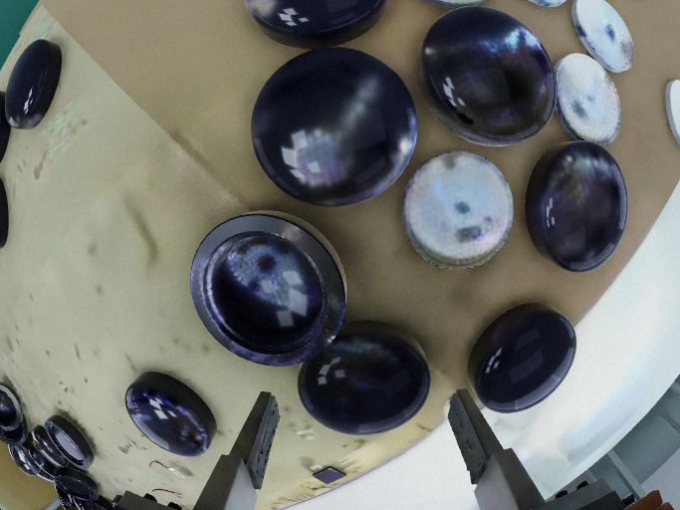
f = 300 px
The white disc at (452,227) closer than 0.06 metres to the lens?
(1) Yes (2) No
(2) No
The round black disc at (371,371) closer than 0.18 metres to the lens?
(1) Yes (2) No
(1) Yes
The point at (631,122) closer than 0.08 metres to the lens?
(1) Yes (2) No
(2) No
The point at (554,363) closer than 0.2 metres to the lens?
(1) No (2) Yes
(2) Yes
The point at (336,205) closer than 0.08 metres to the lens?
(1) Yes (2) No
(2) No
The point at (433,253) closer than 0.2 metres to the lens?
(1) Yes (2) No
(1) Yes
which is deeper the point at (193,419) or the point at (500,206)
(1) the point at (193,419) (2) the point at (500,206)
(1) the point at (193,419)
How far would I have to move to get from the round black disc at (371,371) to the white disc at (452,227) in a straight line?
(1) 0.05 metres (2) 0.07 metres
(2) 0.07 metres
